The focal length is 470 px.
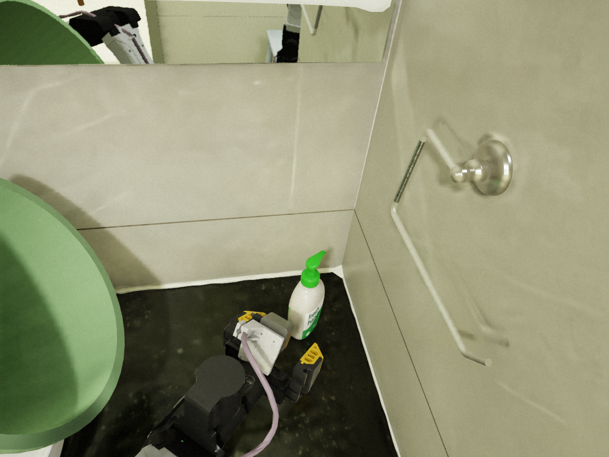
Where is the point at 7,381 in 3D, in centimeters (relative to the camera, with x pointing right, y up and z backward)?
(-39.3, -20.2, -62.4)

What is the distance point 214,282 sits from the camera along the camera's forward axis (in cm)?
87.6

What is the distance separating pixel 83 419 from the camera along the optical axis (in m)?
0.493

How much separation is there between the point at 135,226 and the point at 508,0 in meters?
0.594

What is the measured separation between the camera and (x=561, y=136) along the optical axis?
0.331 metres

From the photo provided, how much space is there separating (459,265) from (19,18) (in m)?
0.525

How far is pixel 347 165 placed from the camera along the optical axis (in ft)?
2.421

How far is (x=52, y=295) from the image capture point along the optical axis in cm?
63.7

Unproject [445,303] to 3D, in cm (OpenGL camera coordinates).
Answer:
(15.4, -8.2, -51.6)

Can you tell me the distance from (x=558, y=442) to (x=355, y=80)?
0.470 metres

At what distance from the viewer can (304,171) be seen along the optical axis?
0.729m

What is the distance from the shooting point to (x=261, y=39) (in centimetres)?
56.1

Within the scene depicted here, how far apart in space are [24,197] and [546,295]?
0.575 m

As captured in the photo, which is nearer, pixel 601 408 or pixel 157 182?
pixel 601 408

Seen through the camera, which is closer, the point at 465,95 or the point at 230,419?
the point at 465,95

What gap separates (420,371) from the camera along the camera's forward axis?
0.596 m

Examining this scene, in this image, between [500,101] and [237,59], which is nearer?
[500,101]
